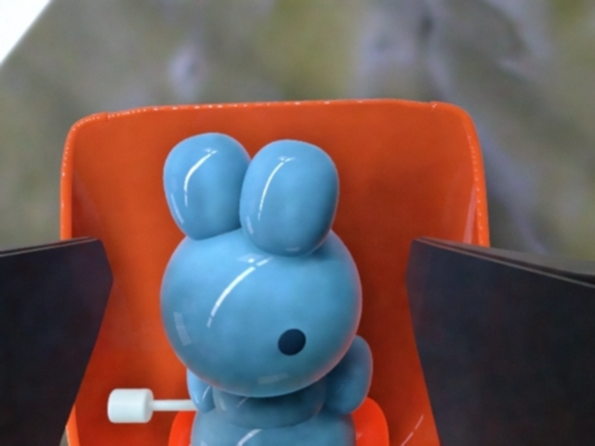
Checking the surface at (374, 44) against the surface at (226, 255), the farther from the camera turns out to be the surface at (374, 44).
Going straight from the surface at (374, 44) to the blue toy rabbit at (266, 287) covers 9.3 centimetres.
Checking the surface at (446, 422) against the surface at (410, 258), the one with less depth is the surface at (446, 422).
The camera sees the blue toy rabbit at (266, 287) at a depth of 10.6 centimetres.
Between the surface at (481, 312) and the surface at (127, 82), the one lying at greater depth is the surface at (127, 82).
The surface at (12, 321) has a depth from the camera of 8.0 centimetres.
